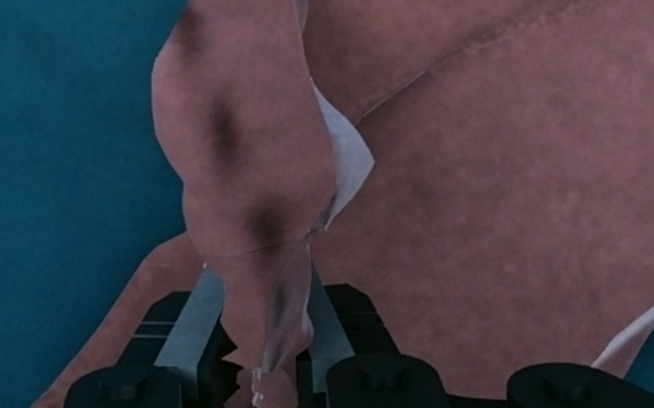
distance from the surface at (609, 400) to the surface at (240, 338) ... 3.7 cm.
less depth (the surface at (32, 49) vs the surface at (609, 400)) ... The surface at (609, 400).
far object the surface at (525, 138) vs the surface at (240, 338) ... The surface at (525, 138).
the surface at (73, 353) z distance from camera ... 19.0 cm.
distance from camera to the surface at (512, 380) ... 11.4 cm.
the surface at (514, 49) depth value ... 16.7 cm.
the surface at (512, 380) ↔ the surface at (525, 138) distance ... 6.4 cm.
